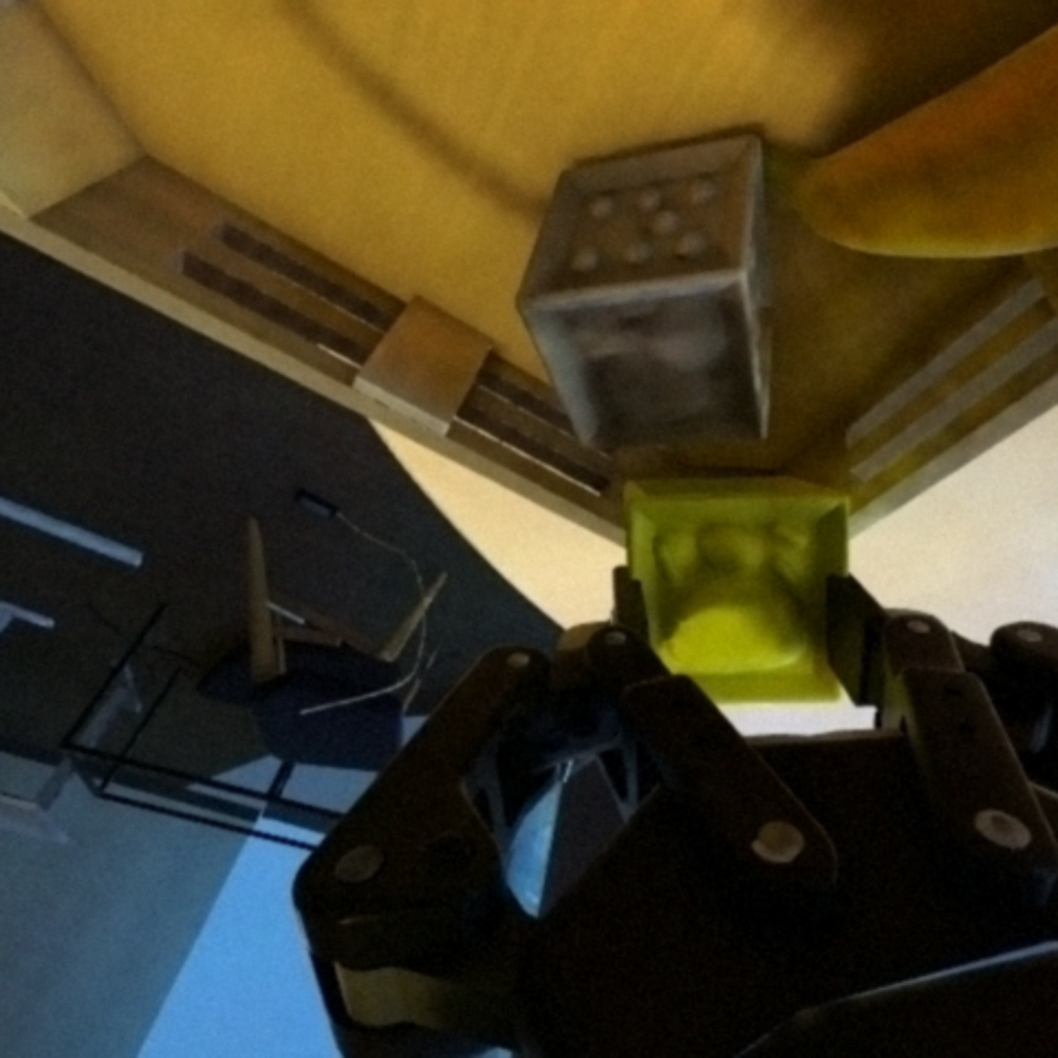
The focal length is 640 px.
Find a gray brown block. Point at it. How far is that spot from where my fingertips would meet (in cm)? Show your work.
Where the fingertips would meet: pixel (724, 597), depth ≈ 17.3 cm
Gray brown block: pixel (686, 307), depth ≈ 14.3 cm
Ahead = object depth - fingertip depth = 14.3 - 17.3 = -3.0 cm
Right of the fingertips ≈ -1.3 cm
Down from the fingertips ≈ -6.8 cm
Distance = √(ahead² + right² + down²) = √((-3.0)² + (-1.3)² + (-6.8)²) = 7.5 cm
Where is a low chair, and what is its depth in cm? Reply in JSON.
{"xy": [371, 737], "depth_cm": 189.2}
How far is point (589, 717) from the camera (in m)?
0.121
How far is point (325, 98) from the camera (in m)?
0.177
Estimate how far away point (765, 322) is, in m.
0.192
